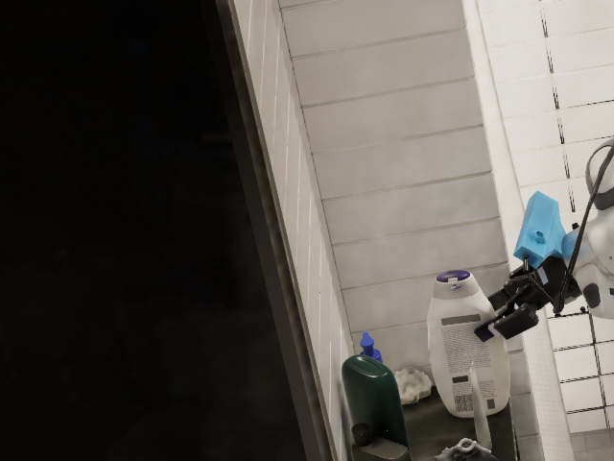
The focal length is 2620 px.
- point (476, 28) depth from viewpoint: 12 feet
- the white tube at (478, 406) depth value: 12 feet
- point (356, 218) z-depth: 12 feet
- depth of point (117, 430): 13 feet
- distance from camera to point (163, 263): 12 feet
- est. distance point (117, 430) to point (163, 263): 1 foot
